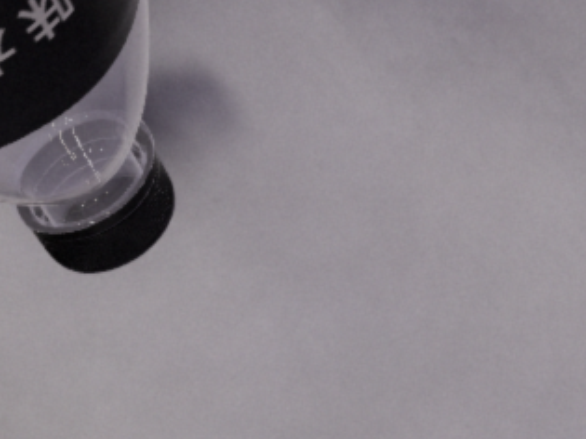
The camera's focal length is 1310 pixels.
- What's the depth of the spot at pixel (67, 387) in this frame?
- About 363 millimeters
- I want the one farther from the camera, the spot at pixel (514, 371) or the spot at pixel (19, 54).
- The spot at pixel (514, 371)
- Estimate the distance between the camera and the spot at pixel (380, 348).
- About 360 millimeters
